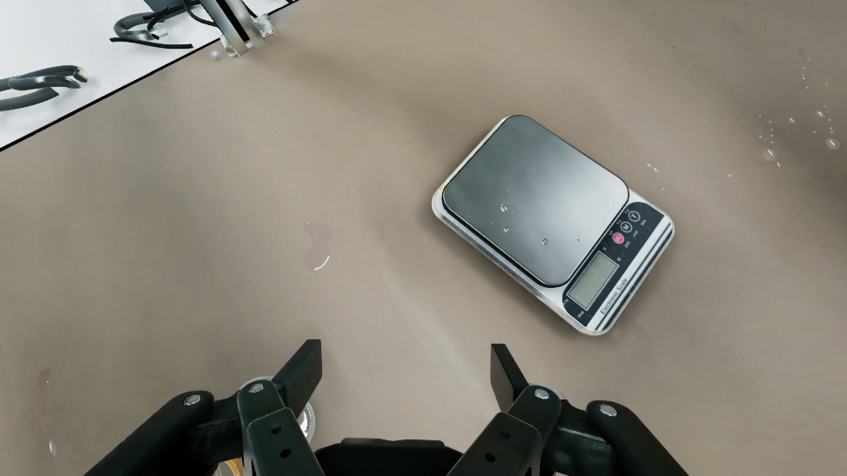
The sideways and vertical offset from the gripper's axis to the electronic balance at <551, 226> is 12.9 cm to the right and 5.9 cm up.
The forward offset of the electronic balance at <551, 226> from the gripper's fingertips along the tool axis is 11.8 cm.
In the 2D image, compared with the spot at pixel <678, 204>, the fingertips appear lower.
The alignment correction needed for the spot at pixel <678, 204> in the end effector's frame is 28.0 cm to the right and 8.1 cm up.
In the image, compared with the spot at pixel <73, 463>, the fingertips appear higher.
